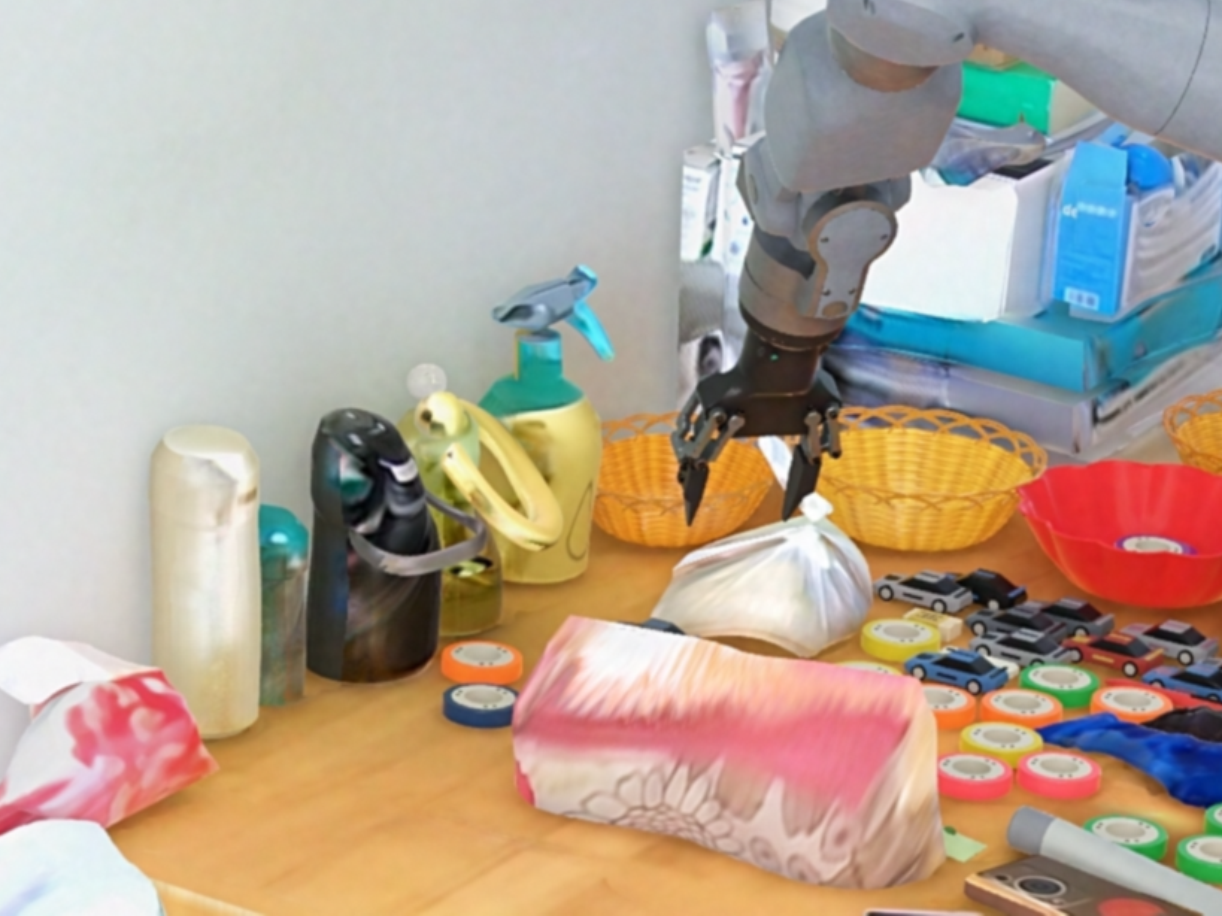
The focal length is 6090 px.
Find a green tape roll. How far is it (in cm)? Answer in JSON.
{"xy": [1216, 864], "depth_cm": 373.6}
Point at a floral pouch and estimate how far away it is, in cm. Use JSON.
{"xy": [869, 767], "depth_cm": 368.3}
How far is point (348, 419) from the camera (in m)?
3.947
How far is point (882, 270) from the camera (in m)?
4.401
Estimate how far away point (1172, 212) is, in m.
4.428
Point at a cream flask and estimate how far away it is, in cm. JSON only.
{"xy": [184, 499], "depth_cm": 380.1}
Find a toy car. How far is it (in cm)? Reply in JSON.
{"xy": [901, 585], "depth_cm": 417.1}
